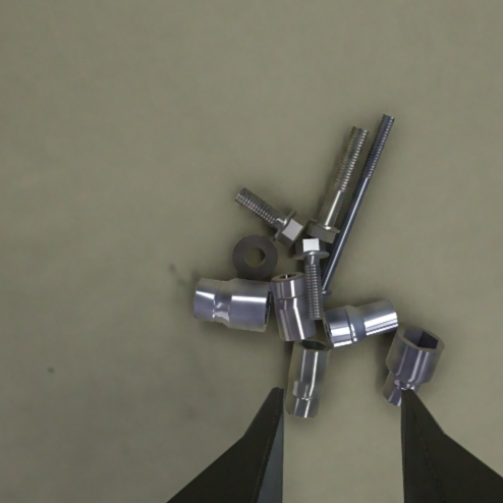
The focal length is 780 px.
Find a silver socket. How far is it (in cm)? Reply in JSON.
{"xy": [314, 378], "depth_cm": 26.5}
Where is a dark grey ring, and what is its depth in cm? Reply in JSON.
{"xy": [244, 270], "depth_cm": 26.2}
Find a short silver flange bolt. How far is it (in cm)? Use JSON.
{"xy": [293, 222], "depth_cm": 25.4}
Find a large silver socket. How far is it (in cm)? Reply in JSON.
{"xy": [407, 347], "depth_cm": 26.0}
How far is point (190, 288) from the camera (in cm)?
26.9
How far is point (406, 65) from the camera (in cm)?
25.8
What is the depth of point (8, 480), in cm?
28.0
